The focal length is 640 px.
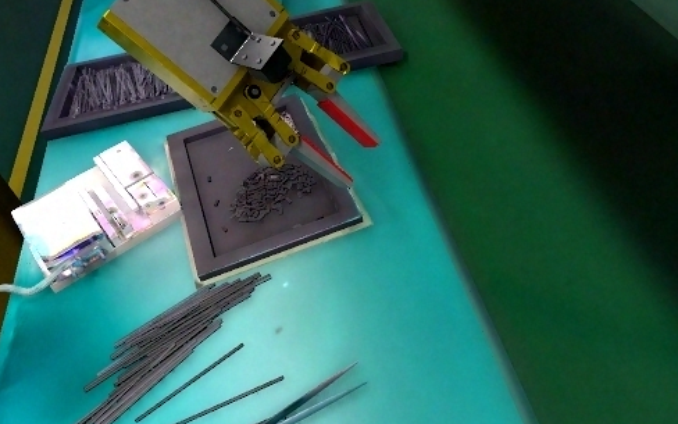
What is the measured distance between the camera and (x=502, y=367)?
51.3 centimetres

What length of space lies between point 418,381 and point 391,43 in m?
0.502

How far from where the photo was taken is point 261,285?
2.049ft

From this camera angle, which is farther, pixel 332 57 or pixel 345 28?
pixel 345 28

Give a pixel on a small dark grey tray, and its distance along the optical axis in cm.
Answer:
(195, 157), 78.3 cm

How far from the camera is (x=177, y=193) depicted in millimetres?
744

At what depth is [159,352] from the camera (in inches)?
23.11

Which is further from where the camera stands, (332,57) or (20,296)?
(20,296)

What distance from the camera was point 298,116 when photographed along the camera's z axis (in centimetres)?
79.1

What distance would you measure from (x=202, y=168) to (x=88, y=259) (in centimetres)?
17.3

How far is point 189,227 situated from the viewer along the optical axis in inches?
26.95

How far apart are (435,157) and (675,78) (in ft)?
1.000

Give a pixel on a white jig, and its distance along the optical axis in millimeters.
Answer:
(121,206), 730 millimeters

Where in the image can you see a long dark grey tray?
(160, 106)

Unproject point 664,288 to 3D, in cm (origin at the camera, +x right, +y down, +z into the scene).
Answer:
(28.3, 6.6, 54.0)

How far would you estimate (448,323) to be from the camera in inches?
21.78

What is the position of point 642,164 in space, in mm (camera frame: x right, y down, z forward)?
(315, -49, 647)

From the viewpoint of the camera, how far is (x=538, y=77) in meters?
0.785

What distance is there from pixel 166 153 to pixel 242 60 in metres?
0.395

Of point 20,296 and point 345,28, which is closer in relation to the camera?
point 20,296
